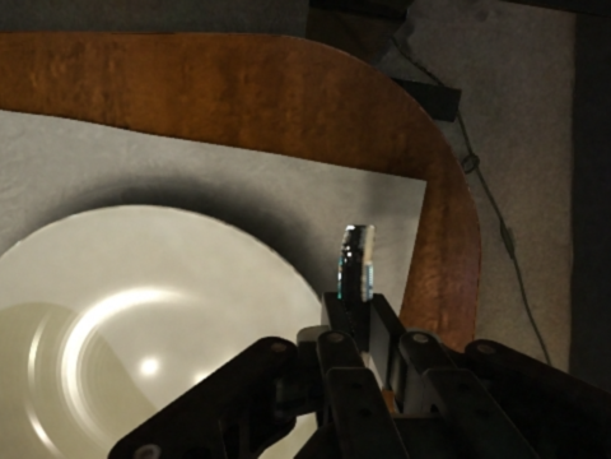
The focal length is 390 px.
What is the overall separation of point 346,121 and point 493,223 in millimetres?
974

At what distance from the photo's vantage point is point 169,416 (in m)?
0.085

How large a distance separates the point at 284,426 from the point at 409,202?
152 mm

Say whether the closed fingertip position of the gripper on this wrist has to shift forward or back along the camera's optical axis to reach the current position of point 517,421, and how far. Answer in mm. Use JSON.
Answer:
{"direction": "back", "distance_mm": 50}

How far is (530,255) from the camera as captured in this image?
3.583 ft

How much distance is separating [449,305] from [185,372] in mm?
168

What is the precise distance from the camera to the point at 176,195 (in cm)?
22.3

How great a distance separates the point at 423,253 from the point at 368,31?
0.752 ft

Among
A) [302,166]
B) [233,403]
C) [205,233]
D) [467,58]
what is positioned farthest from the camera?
[467,58]

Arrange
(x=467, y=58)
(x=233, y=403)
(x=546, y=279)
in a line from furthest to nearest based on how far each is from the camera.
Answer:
(x=546, y=279)
(x=467, y=58)
(x=233, y=403)

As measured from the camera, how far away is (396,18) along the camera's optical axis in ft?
1.060

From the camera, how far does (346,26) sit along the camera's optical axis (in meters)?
0.354

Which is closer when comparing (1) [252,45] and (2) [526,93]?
(1) [252,45]

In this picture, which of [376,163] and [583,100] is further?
[583,100]

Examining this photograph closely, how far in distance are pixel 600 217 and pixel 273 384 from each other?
49.41 inches

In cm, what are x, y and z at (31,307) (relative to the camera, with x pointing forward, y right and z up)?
(21.3, -15.4, -4.4)

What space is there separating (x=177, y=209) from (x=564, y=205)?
116.0cm

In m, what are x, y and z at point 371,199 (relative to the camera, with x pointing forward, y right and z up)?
(0.229, 0.038, 0.018)

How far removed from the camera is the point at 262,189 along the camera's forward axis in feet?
0.738

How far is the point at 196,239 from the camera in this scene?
207 millimetres

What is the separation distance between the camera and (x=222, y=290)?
0.733 ft

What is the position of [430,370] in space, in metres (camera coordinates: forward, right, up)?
(0.101, 0.032, -0.036)

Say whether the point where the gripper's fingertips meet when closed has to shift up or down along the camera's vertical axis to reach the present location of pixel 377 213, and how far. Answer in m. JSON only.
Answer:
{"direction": "up", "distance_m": 0.046}

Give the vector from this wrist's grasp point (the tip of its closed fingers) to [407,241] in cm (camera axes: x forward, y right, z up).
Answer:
(6.6, 4.1, 2.9)

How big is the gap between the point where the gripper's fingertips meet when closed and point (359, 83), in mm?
129

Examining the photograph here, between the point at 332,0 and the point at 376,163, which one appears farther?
the point at 332,0

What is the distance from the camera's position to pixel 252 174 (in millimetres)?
223
